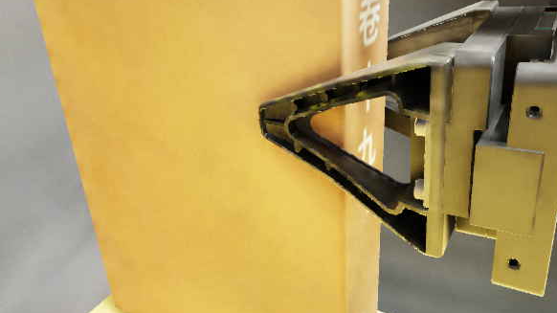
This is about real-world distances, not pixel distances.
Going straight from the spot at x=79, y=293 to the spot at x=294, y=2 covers 77.0 centimetres.
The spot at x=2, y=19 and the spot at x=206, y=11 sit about 35.1 centimetres from each other.
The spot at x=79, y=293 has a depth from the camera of 80.1 centimetres.
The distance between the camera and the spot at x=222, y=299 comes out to 25.8 centimetres.
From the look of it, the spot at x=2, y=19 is 44.1 centimetres from the camera.
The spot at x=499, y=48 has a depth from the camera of 12.7 centimetres.
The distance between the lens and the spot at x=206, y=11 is 18.4 centimetres.
